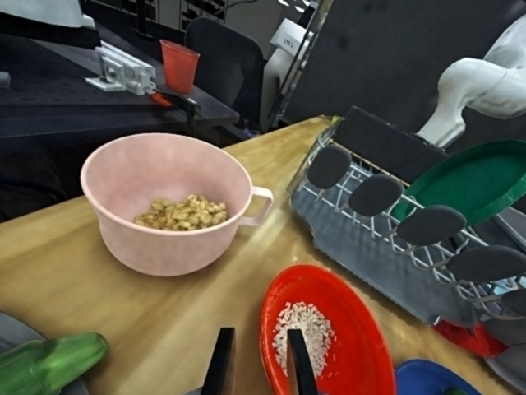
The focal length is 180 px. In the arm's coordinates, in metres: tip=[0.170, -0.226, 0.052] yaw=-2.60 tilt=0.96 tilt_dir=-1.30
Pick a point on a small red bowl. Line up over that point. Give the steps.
Small red bowl: at (348, 374)
Spot straight below the gripper: (223, 365)
Offset right in the picture ≈ 0.102 m
Offset up in the picture ≈ -0.004 m
Picture right, in the arm's axes = (cos(yaw), sin(yaw)) = (cos(-2.60), sin(-2.60)) = (-0.857, -0.516)
Picture up, in the arm's axes = (-sin(yaw), cos(yaw)) = (0.516, -0.857)
Move = offset right · picture right + offset up · picture up = 0.102 · (-0.857, -0.516) + (-0.004) · (0.516, -0.857) = (-0.089, -0.049) m
New position = tip + move = (0.170, -0.226) + (-0.089, -0.049) = (0.081, -0.275) m
Length of the move = √((-0.089)² + (-0.049)²) = 0.102 m
Already lined up (within 0.02 m)? 0.102 ≥ 0.02, so no
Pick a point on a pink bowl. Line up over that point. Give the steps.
Pink bowl: at (127, 173)
Spot straight below the gripper: (223, 365)
Offset right in the picture ≈ -0.128 m
Offset up in the picture ≈ 0.129 m
Picture right, in the arm's axes = (cos(yaw), sin(yaw)) = (cos(-2.60), sin(-2.60)) = (-0.857, -0.516)
Picture up, in the arm's axes = (-sin(yaw), cos(yaw)) = (0.516, -0.857)
Move = offset right · picture right + offset up · picture up = -0.128 · (-0.857, -0.516) + 0.129 · (0.516, -0.857) = (0.176, -0.045) m
New position = tip + move = (0.170, -0.226) + (0.176, -0.045) = (0.346, -0.271) m
Length of the move = √(0.176² + (-0.045)²) = 0.182 m
Already lined up (within 0.02 m)? 0.182 ≥ 0.02, so no
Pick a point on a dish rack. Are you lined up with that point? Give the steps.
Dish rack: at (326, 202)
Spot straight below the gripper: (223, 365)
Offset right in the picture ≈ 0.122 m
Offset up in the picture ≈ 0.183 m
Picture right, in the arm's axes = (cos(yaw), sin(yaw)) = (cos(-2.60), sin(-2.60)) = (-0.857, -0.516)
Picture up, in the arm's axes = (-sin(yaw), cos(yaw)) = (0.516, -0.857)
Move = offset right · picture right + offset up · picture up = 0.122 · (-0.857, -0.516) + 0.183 · (0.516, -0.857) = (-0.010, -0.220) m
New position = tip + move = (0.170, -0.226) + (-0.010, -0.220) = (0.160, -0.446) m
Length of the move = √((-0.010)² + (-0.220)²) = 0.220 m
Lined up (within 0.02 m)? 0.220 ≥ 0.02, so no
